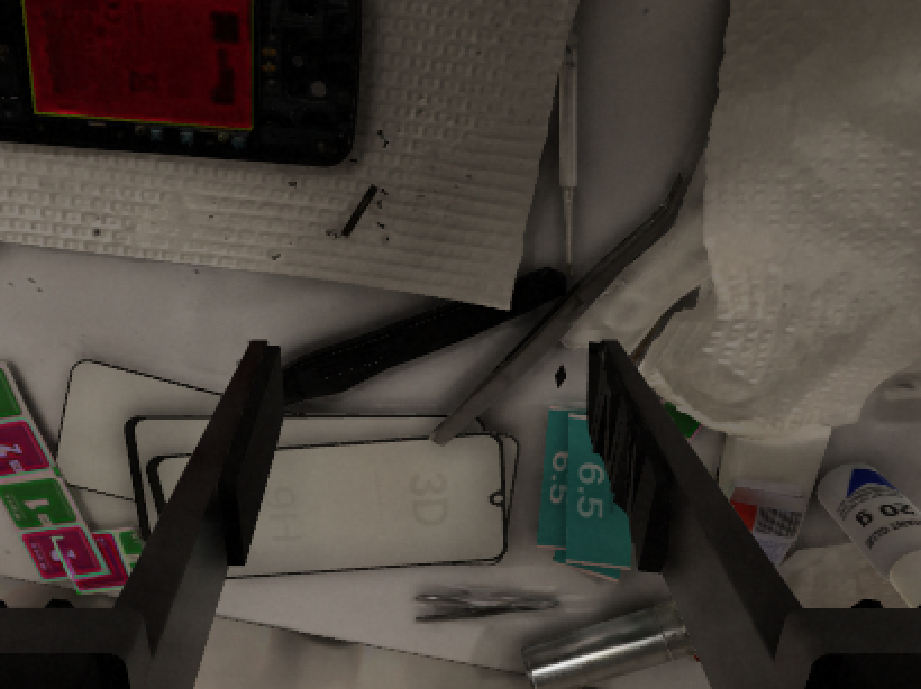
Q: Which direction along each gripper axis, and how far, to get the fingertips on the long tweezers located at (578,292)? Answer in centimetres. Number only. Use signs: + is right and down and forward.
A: (+6, +3, +11)
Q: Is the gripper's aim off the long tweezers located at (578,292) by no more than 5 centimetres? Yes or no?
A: No
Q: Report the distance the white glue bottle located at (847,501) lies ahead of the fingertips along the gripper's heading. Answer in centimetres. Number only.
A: 10
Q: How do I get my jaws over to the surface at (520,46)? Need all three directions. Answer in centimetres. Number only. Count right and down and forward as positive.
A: (+3, -6, +11)
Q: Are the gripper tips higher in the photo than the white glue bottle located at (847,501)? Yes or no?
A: Yes
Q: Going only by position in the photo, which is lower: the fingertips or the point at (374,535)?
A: The point at (374,535)
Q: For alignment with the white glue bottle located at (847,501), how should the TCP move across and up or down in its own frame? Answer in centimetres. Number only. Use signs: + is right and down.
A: (+18, +12)
